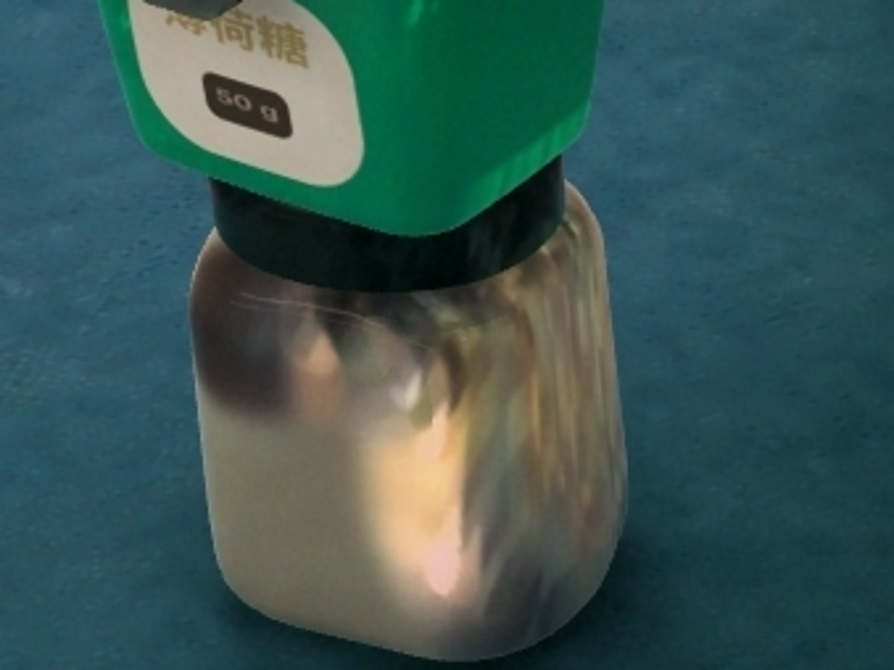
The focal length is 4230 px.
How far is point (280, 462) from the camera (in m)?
0.808
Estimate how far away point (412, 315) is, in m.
0.784
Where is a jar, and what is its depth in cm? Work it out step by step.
Pixel: (396, 460)
Edge pixels: (203, 454), (621, 409)
Apparent size = sqrt((621 - 203)^2 + (454 - 409)^2) = 420 px
True size ≈ 8.3 cm
Distance from the camera = focal length * true size / apparent size = 4230 * 8.3 / 420 = 83.6 cm
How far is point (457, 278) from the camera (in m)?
0.784
